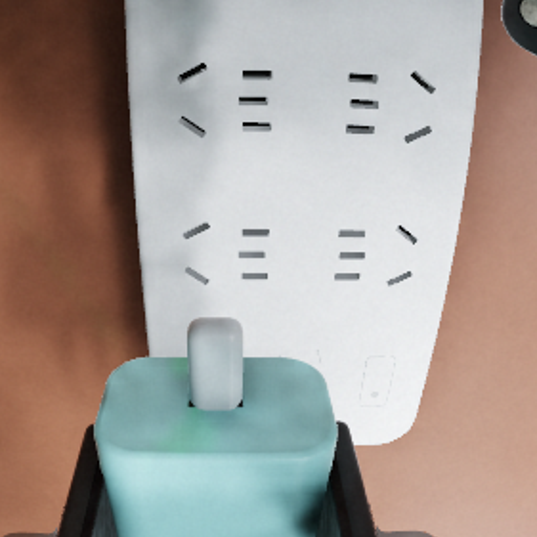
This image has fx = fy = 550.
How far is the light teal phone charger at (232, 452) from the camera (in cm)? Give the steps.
Physical span ~ 4.0 cm
Endpoints: (97, 452), (334, 452)
Span in the image = 334 - 97 = 237 px
Depth = focal length * physical span / span in the image = 550 * 4.0 / 237 = 9.3 cm
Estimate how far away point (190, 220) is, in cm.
14.2
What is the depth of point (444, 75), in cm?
12.1
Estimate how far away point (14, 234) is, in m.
0.174
